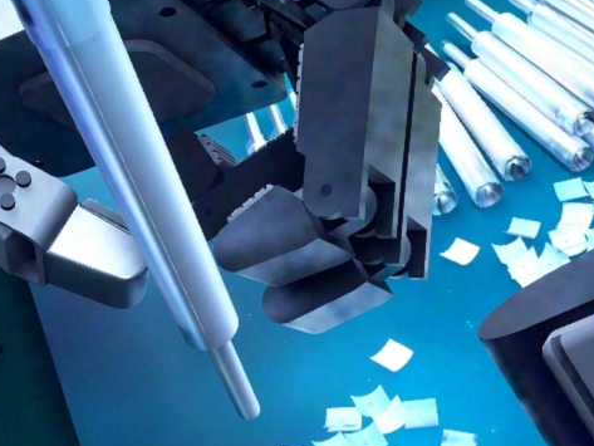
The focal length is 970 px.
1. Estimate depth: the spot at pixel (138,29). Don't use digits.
two hundred eighty-four millimetres
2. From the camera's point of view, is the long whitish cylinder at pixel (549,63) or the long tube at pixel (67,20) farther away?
the long whitish cylinder
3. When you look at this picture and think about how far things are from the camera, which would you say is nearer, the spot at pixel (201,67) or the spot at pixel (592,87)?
the spot at pixel (201,67)
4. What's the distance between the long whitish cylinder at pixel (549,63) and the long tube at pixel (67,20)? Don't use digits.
four hundred thirteen millimetres
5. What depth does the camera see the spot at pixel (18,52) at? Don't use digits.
two hundred eighty-four millimetres
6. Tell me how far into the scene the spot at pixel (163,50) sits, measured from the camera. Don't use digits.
two hundred ninety-five millimetres
